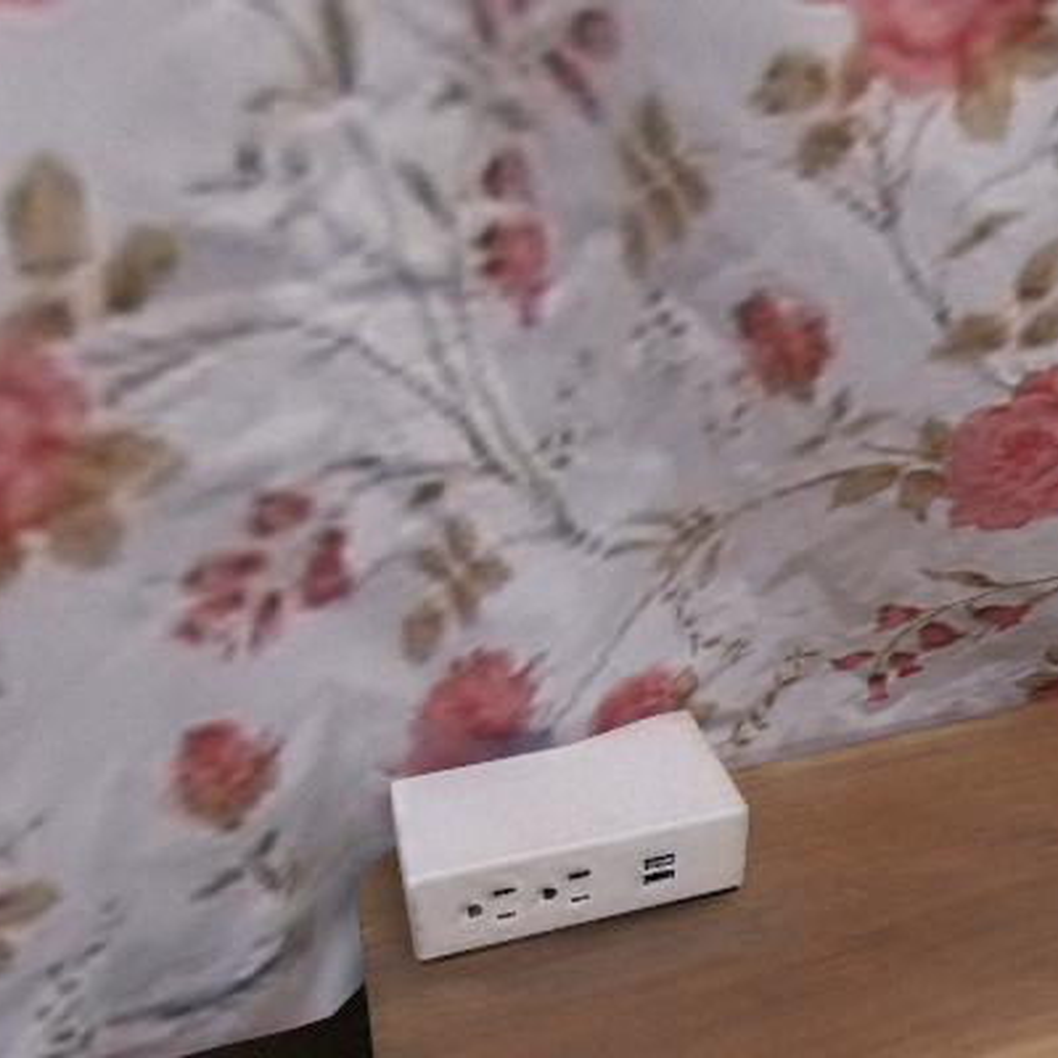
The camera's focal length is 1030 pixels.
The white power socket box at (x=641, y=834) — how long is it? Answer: Somewhere around 0.138 m.
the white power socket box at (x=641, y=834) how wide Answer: That'd be about 0.073 m.
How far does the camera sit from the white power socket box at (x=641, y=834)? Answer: Estimated at 0.405 m.
